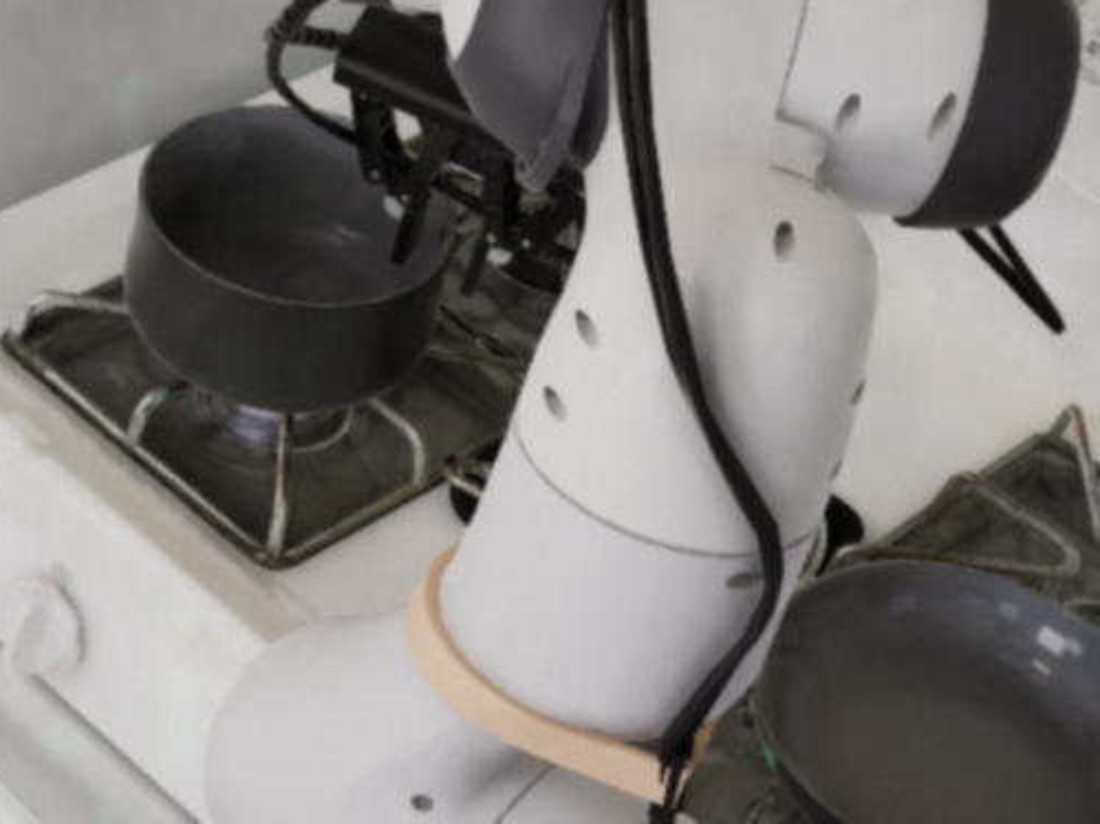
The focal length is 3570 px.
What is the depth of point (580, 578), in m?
1.18
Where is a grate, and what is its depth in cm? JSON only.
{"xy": [951, 492], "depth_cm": 191.3}
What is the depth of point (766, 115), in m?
1.17
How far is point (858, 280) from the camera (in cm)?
114.5
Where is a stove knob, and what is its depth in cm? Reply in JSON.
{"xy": [34, 644], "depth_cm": 182.8}
